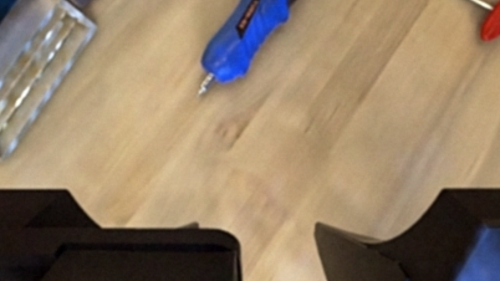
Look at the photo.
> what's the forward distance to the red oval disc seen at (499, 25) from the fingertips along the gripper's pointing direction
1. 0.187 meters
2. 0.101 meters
1. 0.187 meters
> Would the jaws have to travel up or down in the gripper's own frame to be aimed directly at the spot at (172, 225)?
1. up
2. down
2. down
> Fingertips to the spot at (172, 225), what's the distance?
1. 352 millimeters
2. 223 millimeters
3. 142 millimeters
3. 142 millimeters
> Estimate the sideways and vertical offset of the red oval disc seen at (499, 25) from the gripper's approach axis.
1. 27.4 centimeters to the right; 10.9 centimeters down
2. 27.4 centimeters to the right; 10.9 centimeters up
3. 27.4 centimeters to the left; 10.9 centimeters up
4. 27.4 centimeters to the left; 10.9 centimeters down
2. 27.4 centimeters to the right; 10.9 centimeters up
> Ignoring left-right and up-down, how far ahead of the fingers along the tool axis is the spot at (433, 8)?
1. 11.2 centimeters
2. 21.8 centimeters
2. 21.8 centimeters
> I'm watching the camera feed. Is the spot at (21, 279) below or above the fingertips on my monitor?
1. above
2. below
2. below
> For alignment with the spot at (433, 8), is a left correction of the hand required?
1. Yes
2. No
2. No
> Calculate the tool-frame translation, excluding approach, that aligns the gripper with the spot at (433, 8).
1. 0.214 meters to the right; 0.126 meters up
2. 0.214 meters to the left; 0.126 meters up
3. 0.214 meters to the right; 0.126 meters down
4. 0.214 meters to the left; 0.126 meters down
1. 0.214 meters to the right; 0.126 meters up
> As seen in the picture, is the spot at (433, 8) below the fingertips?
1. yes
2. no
2. no
